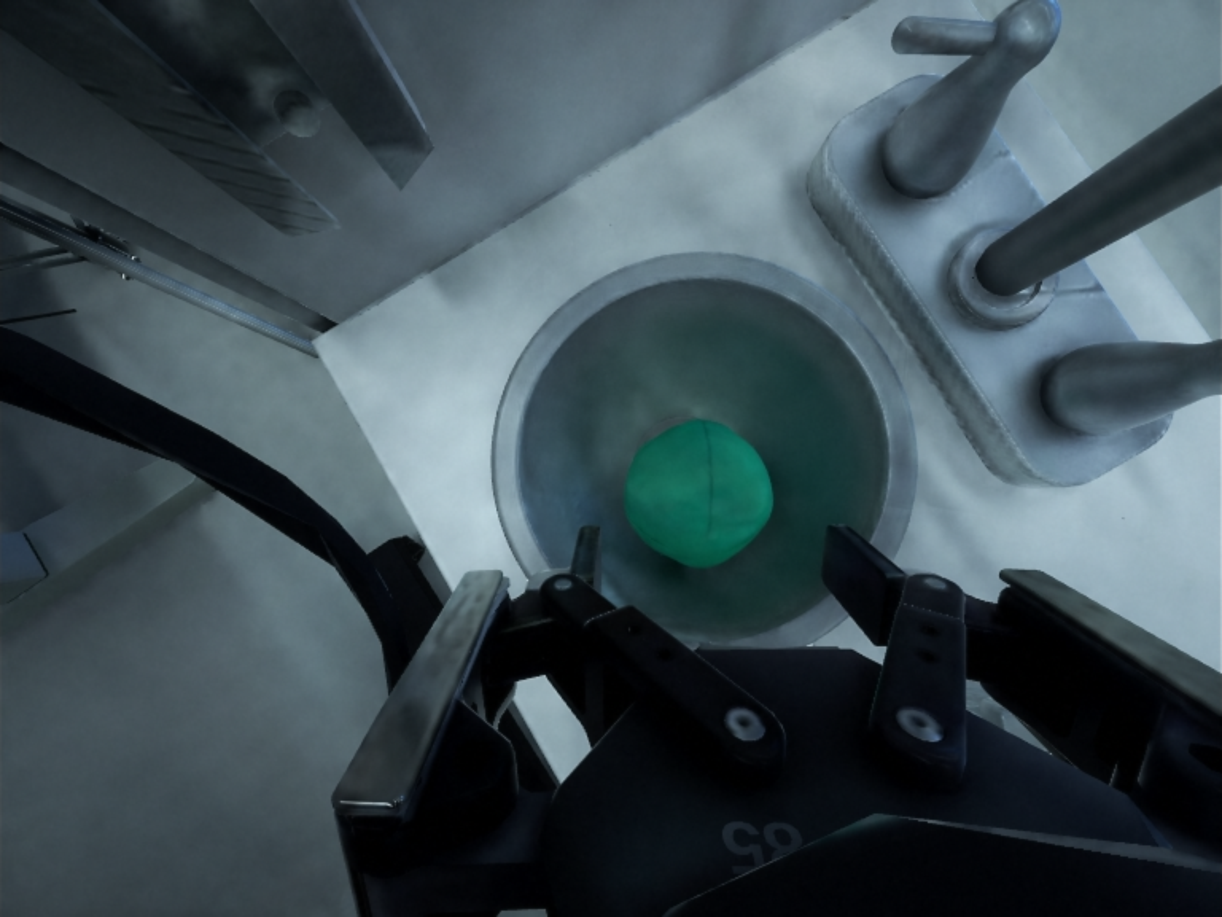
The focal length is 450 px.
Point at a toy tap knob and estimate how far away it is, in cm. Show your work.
Location: (1101, 405)
Endpoints: (1130, 340), (1131, 427)
Size in the image = √((1131 − 1130)² + (427 − 340)²) = 87 px
True size ≈ 2.6 cm
Depth = focal length × true size ÷ size in the image = 450 × 2.6 ÷ 87 = 13.4 cm
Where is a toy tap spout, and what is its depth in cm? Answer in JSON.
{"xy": [1136, 175], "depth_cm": 10.8}
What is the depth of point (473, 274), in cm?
18.5
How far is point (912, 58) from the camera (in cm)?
18.2
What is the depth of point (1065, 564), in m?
0.17
